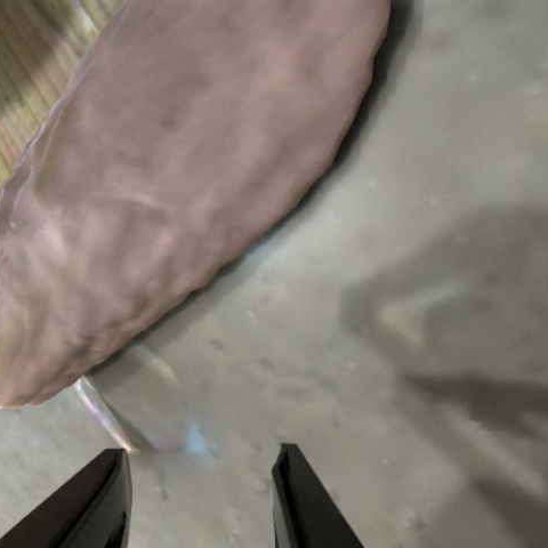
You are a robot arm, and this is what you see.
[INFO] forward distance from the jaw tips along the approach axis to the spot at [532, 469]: 4.0 centimetres.
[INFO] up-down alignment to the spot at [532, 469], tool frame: 3.9 centimetres down.
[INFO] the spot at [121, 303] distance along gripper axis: 6.8 centimetres.
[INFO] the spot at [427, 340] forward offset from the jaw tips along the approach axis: 5.8 centimetres.
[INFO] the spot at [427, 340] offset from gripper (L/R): 7.0 centimetres to the right.
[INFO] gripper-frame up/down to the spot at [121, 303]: 0.9 centimetres up.
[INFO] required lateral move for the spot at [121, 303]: Left.
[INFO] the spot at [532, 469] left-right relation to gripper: Right.
